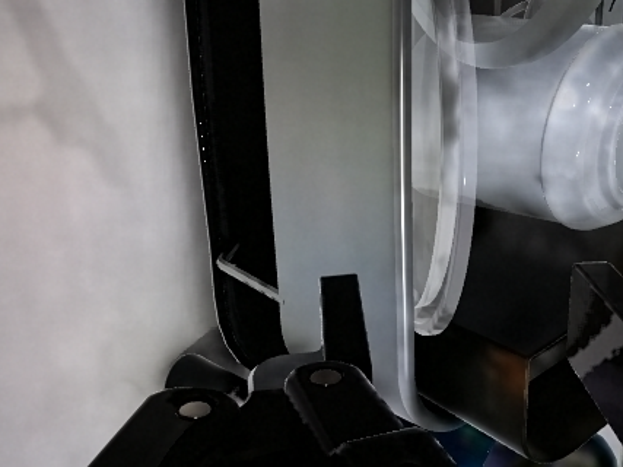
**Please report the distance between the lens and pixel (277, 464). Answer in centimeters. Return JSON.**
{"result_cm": 11.6}

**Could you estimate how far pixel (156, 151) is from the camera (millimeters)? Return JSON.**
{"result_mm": 355}

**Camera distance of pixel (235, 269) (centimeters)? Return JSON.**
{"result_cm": 35.0}

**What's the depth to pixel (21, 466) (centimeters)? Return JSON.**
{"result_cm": 34.3}

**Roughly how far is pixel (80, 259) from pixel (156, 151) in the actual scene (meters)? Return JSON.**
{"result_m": 0.053}

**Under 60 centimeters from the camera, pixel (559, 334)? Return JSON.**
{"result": true}

